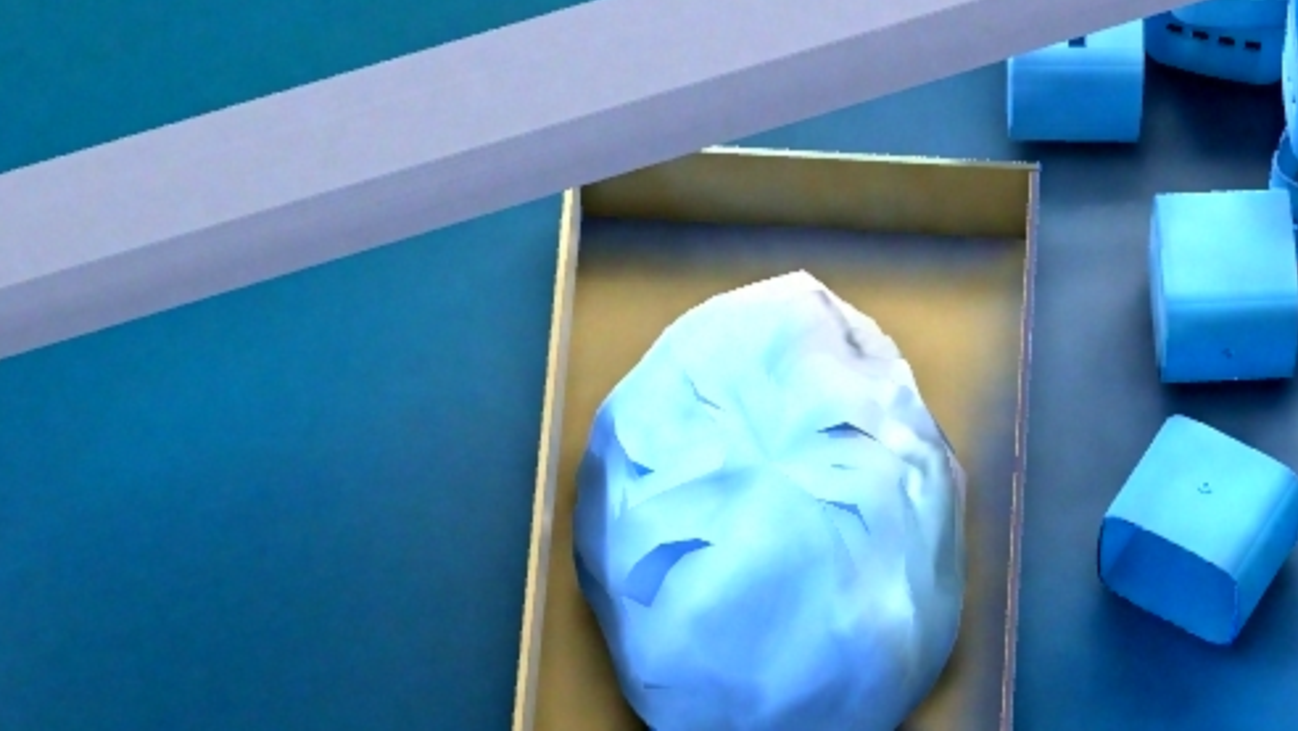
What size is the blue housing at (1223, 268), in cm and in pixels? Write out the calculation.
Actual span ≈ 9.2 cm
Edge pixels: (1220, 192), (1228, 379)
Span in pixels = sqrt((1228 - 1220)^2 + (379 - 192)^2) = 187 px
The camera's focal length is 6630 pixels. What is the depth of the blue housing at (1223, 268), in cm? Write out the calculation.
Distance from the camera = focal length * actual span / span in pixels = 6630 * 9.2 / 187 = 326.2 cm
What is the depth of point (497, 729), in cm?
314.2
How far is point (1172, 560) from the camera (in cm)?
319.1
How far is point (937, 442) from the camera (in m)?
3.163
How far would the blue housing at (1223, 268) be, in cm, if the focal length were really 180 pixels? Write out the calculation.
Distance from the camera = focal length * actual span / span in pixels = 180 * 9.2 / 187 = 8.9 cm
